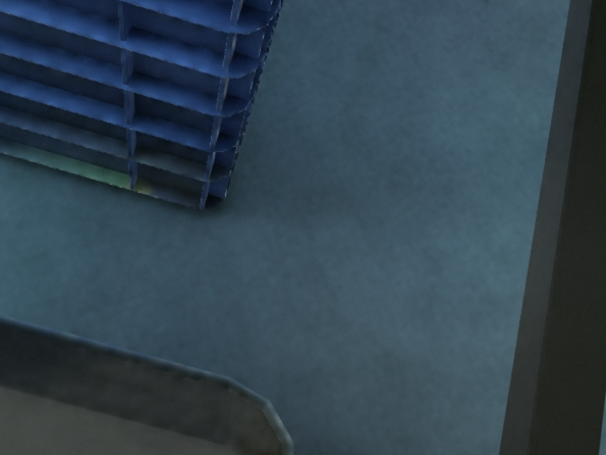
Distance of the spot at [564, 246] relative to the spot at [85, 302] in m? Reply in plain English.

The spot at [564, 246] lies at a distance from the spot at [85, 302] of about 0.332 m.

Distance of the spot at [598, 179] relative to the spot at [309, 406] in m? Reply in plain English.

The spot at [598, 179] lies at a distance from the spot at [309, 406] of about 0.254 m.

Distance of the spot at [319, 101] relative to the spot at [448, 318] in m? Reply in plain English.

The spot at [319, 101] lies at a distance from the spot at [448, 318] of about 0.207 m.

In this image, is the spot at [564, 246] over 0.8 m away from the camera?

No

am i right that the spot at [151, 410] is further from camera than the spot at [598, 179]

No

